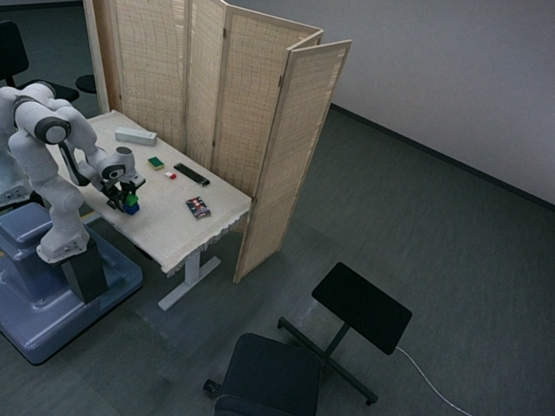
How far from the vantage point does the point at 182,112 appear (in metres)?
2.573

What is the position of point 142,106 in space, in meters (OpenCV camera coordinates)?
(-1.047, -0.782, 2.553)

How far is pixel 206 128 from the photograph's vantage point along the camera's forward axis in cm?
233.9

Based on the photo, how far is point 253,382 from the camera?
1.567m

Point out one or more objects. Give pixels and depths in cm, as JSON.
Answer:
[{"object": "long grey box", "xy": [133, 137], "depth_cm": 228.3}, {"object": "black stand", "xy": [382, 329], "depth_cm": 160.1}, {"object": "dark patterned packet", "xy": [195, 206], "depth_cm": 196.2}, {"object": "long black flat bar", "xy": [189, 173], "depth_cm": 216.9}]

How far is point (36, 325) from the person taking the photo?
68.51 inches

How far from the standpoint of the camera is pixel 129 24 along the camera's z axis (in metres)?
2.181

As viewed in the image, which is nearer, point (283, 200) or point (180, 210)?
point (180, 210)

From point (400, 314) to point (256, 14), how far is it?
1738mm

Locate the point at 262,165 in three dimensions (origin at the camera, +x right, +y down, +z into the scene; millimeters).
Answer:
(-84, -231, 1791)

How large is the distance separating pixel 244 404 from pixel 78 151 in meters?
1.897

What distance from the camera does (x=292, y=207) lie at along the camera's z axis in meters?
2.459

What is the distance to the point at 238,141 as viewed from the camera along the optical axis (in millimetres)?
2265

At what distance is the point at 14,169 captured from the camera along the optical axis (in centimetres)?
166.7

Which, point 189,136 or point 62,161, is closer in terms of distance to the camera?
point 62,161

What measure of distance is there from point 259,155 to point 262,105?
370mm

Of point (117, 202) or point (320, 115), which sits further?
point (320, 115)

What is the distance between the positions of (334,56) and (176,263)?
4.341 ft
